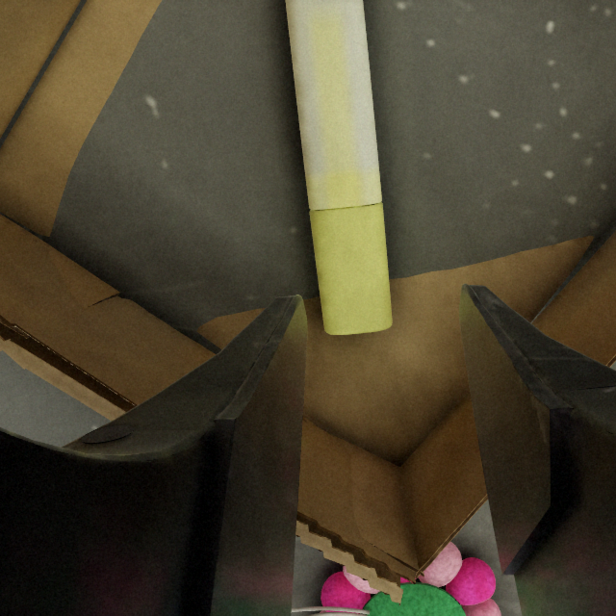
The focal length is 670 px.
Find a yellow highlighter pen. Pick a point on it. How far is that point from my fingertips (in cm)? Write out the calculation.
Where the fingertips would meet: pixel (376, 285), depth ≈ 14.4 cm
Yellow highlighter pen: pixel (330, 109), depth ≈ 20.3 cm
Forward = object depth - fingertip depth = 20.3 - 14.4 = 5.9 cm
Right of the fingertips ≈ -1.2 cm
Down from the fingertips ≈ -5.5 cm
Straight-line distance = sqrt(forward^2 + right^2 + down^2) = sqrt(5.9^2 + (-1.2)^2 + (-5.5)^2) = 8.2 cm
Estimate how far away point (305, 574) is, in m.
0.265
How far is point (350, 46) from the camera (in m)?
0.199
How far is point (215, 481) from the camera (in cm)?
7.7
